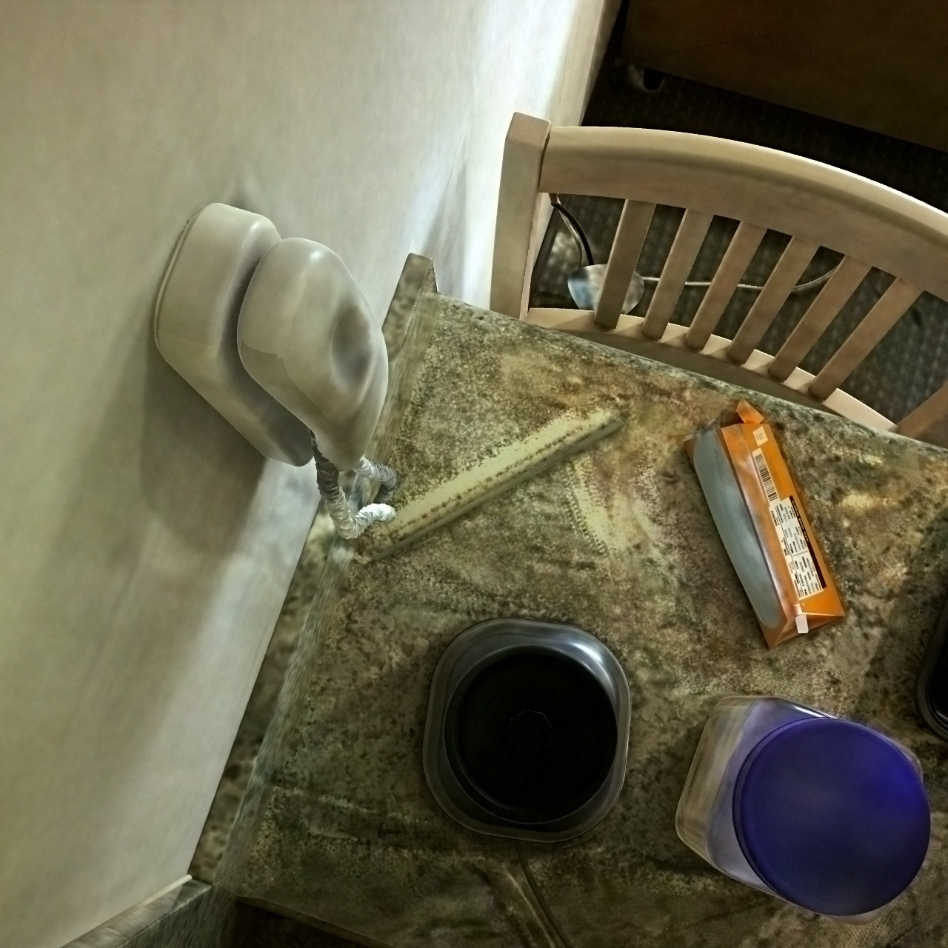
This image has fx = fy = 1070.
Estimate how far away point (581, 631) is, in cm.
81.1
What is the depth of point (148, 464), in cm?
42.9
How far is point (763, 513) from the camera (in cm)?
80.7
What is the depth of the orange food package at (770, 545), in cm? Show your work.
Real size: about 16.5 cm
Endpoints: (723, 427), (806, 633)
Apparent size = sqrt((806 - 723)^2 + (633 - 427)^2) = 222 px
Depth = focal length * real size / apparent size = 1070 * 16.5 / 222 = 79.5 cm
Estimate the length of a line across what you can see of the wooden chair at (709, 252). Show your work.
Real size: about 36.2 cm
Endpoints: (499, 189), (904, 312)
Apparent size = sqrt((904 - 499)^2 + (312 - 189)^2) = 423 px
